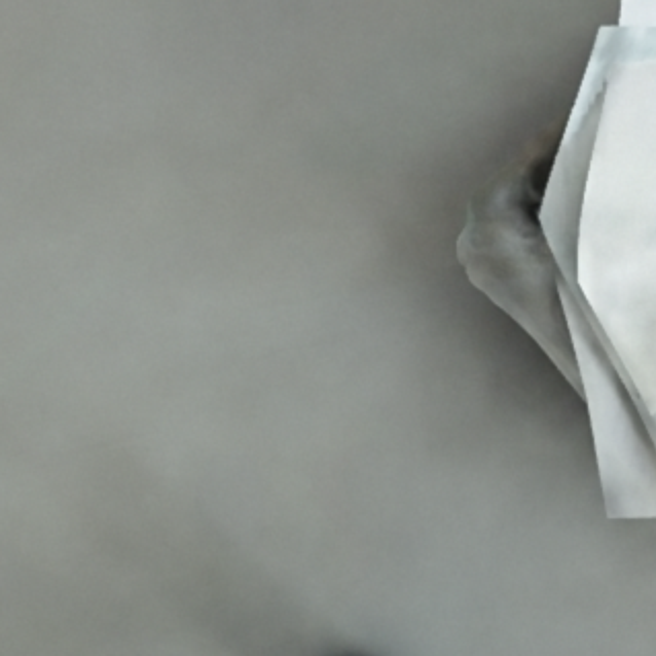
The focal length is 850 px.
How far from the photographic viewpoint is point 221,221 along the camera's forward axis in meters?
0.28

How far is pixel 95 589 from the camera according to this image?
0.915ft

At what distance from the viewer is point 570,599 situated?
10.79 inches

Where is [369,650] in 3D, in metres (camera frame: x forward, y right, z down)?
(0.276, 0.014, 0.110)

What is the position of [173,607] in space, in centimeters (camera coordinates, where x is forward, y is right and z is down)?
(27.8, -5.2, 9.5)

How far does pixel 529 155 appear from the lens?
18.7 centimetres

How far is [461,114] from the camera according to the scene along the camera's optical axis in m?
0.28

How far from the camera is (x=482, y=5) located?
10.95 inches

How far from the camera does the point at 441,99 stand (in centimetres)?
27.8

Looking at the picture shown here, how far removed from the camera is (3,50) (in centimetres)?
28.2

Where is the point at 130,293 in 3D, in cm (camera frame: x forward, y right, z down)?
(28.0, -6.4, -1.0)

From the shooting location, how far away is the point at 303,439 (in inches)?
10.93
